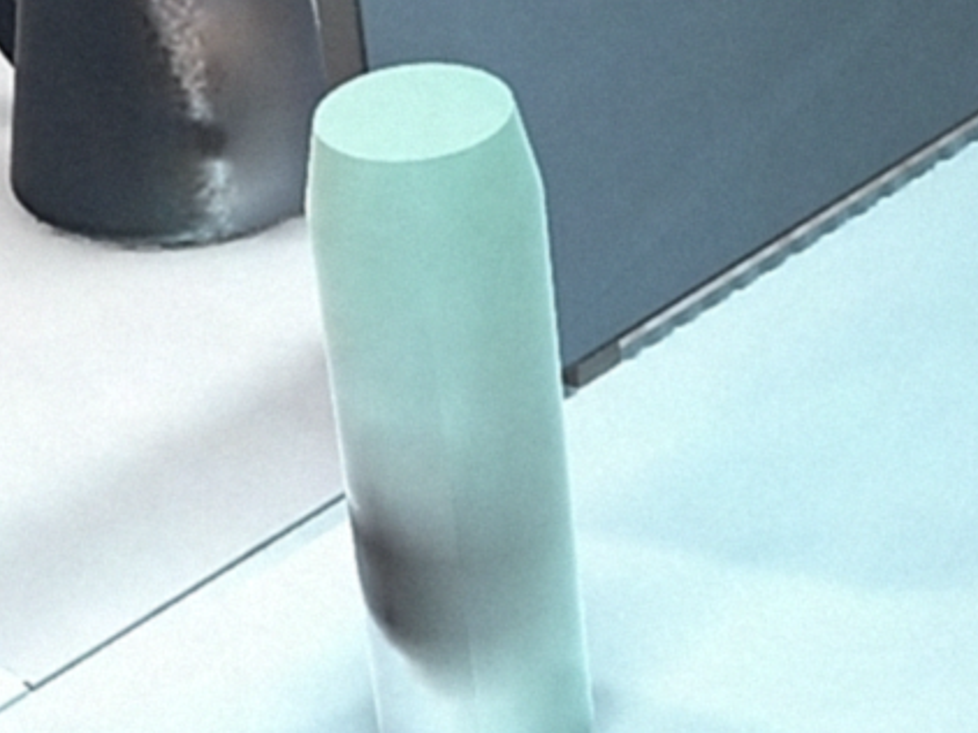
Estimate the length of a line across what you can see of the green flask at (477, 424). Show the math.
Physical size ≈ 7.0 cm
Endpoints: (338, 438), (565, 416)
Size in the image = √((565 − 338)² + (438 − 416)²) = 228 px
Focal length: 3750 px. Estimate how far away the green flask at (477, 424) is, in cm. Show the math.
Distance = focal length × physical size ÷ size in the image = 3750 × 7.0 ÷ 228 = 115.1 cm
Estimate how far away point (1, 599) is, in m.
1.340
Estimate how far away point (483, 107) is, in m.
1.115
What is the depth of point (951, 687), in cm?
121.2
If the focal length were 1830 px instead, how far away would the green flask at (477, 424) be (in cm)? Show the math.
Distance = focal length × physical size ÷ size in the image = 1830 × 7.0 ÷ 228 = 56.2 cm
